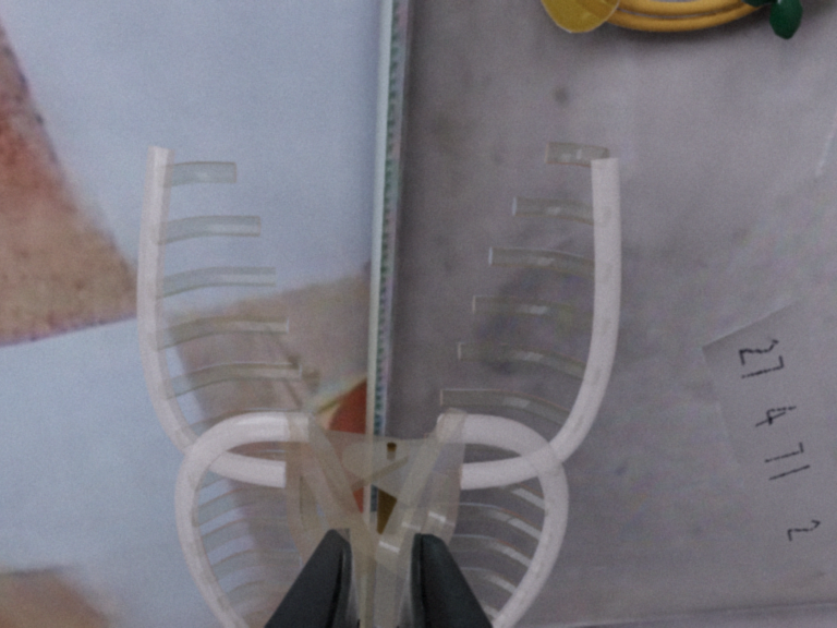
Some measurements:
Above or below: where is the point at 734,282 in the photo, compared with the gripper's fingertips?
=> above
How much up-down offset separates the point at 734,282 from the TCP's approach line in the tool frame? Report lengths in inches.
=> up by 1 inch
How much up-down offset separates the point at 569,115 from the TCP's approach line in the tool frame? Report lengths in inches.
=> up by 2 inches
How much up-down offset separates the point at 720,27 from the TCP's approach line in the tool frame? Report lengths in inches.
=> up by 3 inches
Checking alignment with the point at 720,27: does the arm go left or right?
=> right
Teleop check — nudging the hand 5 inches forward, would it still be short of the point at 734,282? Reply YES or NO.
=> NO
